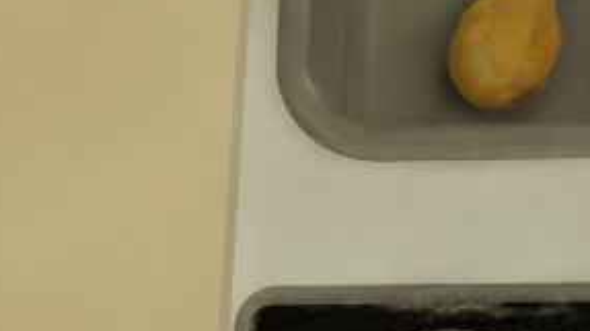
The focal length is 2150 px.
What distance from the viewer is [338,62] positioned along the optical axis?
33.75 inches

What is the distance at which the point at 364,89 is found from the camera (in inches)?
34.33

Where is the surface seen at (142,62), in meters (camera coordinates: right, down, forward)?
(-0.022, -0.015, 0.312)

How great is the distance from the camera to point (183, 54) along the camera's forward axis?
1.024 ft

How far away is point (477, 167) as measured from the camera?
77.9 cm

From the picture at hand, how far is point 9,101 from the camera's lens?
312mm

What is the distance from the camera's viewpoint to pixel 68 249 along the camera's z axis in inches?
11.82

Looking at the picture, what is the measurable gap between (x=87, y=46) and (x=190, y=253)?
0.123 feet

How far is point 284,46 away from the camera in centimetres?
80.5

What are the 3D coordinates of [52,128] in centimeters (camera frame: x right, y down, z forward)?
(-3.5, -0.5, 30.9)

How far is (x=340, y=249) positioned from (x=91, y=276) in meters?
0.47

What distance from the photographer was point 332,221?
0.78 meters
